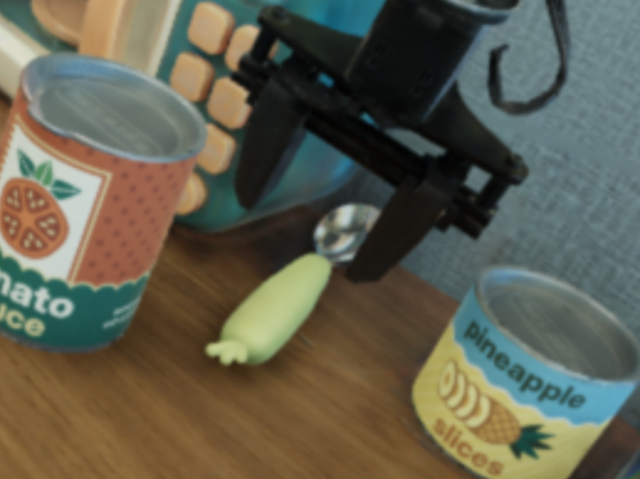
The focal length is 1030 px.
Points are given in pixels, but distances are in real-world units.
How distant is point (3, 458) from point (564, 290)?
22.9 cm

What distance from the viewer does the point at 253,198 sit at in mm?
364

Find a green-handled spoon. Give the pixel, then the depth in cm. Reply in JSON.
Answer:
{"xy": [265, 312], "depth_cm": 39.2}

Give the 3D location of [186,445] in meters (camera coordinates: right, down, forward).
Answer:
(-0.044, 0.068, 0.339)

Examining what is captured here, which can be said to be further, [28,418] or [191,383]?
[191,383]

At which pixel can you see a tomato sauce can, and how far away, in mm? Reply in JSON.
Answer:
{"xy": [43, 206], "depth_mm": 318}

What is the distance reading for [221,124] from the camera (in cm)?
41.7

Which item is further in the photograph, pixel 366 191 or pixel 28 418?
pixel 366 191

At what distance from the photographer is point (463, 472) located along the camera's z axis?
15.39 inches

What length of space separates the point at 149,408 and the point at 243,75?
0.118m

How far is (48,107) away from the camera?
0.328 m

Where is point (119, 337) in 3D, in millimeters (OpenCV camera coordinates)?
(-73, 35, 368)

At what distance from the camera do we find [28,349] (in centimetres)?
34.4

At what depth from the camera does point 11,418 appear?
315 mm

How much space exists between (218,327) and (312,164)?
0.089 meters

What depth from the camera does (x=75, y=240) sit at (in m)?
0.323

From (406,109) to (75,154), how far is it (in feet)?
0.341

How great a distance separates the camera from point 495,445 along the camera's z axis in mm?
384
